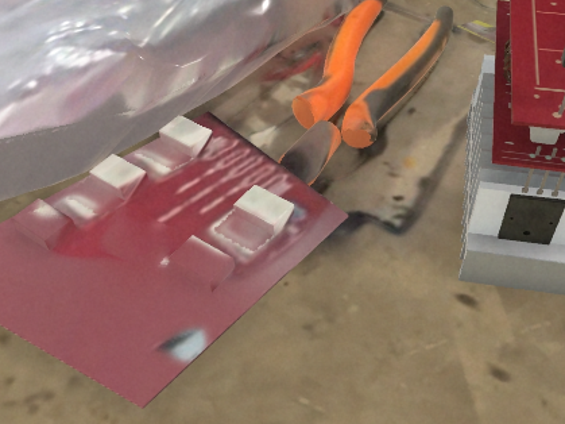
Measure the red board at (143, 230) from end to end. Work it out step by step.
Actual size ≈ 13.2 cm
Edges: (27, 340), (243, 137)
Size in the image = √((243 − 27)² + (340 − 137)²) = 296 px
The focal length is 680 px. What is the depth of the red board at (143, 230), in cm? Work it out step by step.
Depth = focal length × actual size ÷ size in the image = 680 × 13.2 ÷ 296 = 30.3 cm
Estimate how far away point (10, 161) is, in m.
0.295
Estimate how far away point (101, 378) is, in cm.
25.1
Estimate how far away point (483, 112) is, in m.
0.294
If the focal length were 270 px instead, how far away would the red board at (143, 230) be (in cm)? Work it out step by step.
Depth = focal length × actual size ÷ size in the image = 270 × 13.2 ÷ 296 = 12.0 cm
